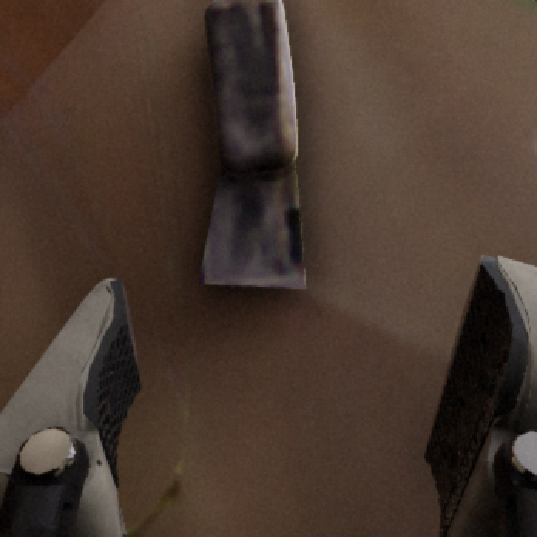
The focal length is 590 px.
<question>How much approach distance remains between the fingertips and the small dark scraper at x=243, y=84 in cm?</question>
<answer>~7.1 centimetres</answer>
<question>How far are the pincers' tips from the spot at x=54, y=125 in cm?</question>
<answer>~11.7 centimetres</answer>
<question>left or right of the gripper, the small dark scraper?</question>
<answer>Left</answer>
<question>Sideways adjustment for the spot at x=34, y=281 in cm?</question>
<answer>Left by 8.4 centimetres</answer>
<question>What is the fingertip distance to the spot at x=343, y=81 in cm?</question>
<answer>~8.6 centimetres</answer>
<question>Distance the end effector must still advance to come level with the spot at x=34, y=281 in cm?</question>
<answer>~3.7 centimetres</answer>
